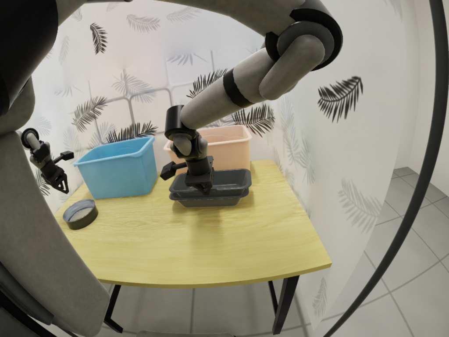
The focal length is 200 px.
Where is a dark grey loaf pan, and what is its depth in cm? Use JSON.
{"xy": [199, 200], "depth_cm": 61.6}
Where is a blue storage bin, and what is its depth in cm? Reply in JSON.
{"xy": [109, 175], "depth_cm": 68.9}
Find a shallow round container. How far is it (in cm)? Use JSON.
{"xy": [85, 210], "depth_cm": 66.7}
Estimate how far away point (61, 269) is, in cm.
15.7
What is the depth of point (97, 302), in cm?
19.9
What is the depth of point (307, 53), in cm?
16.0
